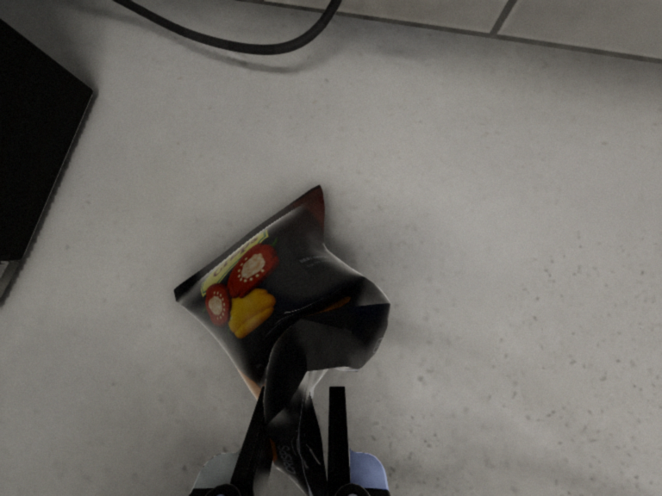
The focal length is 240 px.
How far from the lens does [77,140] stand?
211 millimetres

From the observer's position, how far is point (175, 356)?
0.179 metres

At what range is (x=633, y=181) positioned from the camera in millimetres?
179

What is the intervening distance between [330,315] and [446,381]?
0.390ft

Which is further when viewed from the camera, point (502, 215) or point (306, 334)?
point (502, 215)

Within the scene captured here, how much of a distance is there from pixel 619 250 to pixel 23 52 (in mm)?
440

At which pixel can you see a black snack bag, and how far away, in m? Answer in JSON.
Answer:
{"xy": [258, 284], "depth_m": 0.119}

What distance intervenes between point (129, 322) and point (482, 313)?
262 mm

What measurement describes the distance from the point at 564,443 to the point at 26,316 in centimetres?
40.0

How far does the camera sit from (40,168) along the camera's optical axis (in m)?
0.190

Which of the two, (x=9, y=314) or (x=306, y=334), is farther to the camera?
(x=9, y=314)

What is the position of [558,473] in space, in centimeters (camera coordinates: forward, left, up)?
(15.5, -14.6, -14.5)

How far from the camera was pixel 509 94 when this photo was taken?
195 mm

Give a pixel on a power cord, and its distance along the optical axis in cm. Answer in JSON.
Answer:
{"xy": [284, 46], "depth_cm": 16.6}

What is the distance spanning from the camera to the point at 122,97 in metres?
0.215

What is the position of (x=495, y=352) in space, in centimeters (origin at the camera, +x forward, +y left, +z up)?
(16.8, -11.4, -7.3)

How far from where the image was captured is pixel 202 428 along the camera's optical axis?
0.171 m

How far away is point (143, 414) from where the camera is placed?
0.573ft

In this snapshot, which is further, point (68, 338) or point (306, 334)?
point (68, 338)
